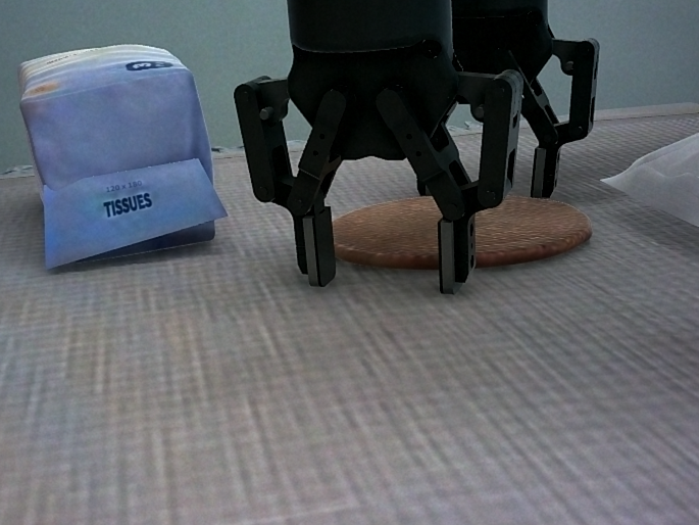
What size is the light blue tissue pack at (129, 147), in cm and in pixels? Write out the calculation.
Actual span ≈ 10.3 cm
Edges: (31, 164), (208, 135)
Span in pixels = sqrt((208 - 31)^2 + (164 - 135)^2) = 179 px
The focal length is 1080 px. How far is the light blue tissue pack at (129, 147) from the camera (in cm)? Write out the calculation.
Distance = focal length * actual span / span in pixels = 1080 * 10.3 / 179 = 62.1 cm
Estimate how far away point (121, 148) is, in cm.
61.8
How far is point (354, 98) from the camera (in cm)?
50.1
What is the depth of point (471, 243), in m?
0.518
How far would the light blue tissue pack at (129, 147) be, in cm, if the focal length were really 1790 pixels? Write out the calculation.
Distance = focal length * actual span / span in pixels = 1790 * 10.3 / 179 = 103.0 cm
